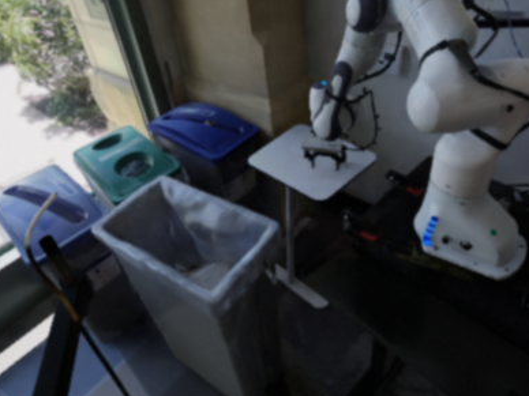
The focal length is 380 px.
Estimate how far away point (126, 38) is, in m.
1.78
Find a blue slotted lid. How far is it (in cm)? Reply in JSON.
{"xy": [194, 138], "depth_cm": 164.4}
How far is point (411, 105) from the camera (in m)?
0.66
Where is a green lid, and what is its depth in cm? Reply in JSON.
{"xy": [168, 166], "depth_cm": 147.9}
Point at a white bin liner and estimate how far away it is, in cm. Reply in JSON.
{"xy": [175, 240], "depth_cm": 126.8}
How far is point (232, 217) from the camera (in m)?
1.11
